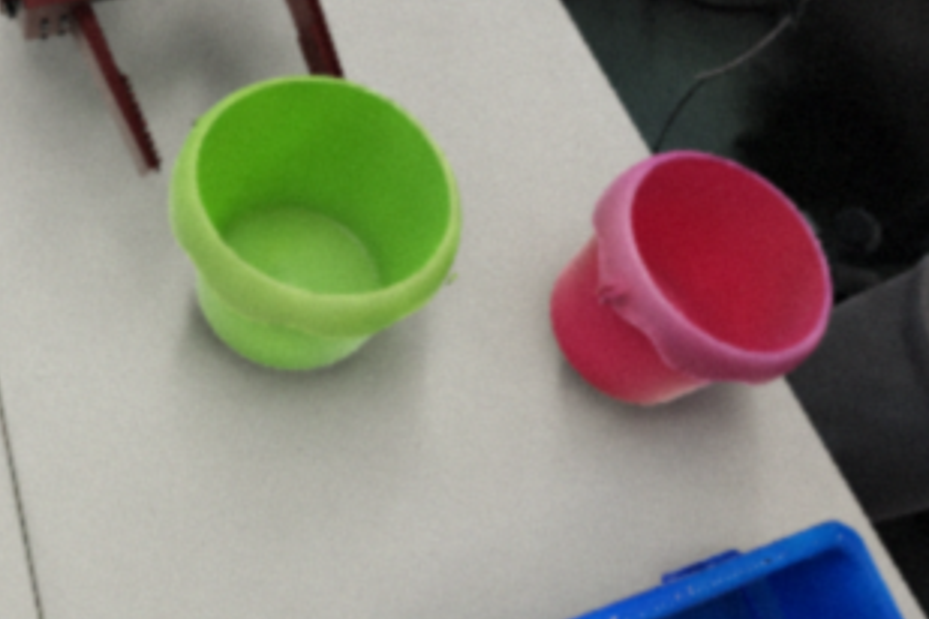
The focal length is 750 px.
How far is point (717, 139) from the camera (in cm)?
162.0
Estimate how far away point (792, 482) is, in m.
0.412
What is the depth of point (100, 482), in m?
0.315
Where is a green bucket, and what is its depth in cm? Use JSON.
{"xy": [269, 208], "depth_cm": 39.6}
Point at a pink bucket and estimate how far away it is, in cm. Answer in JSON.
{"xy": [683, 301], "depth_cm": 44.2}
